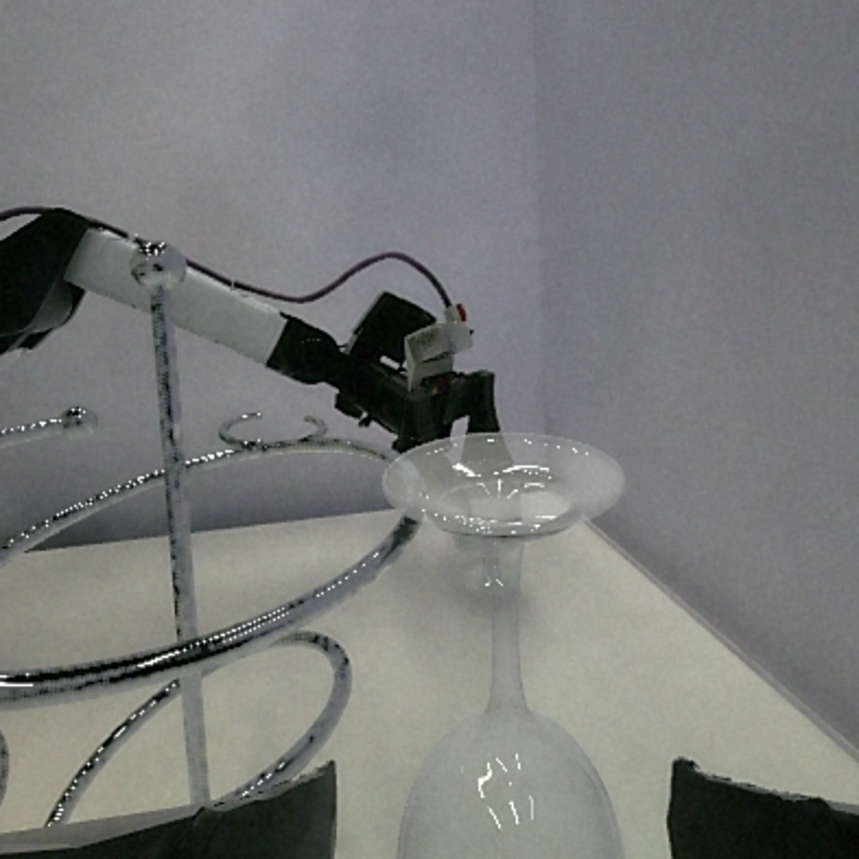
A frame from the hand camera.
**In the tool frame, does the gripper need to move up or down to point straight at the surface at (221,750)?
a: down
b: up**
a

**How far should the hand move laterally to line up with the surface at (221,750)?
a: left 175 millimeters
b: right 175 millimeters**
a

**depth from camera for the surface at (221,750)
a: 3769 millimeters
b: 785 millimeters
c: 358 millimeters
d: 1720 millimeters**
c

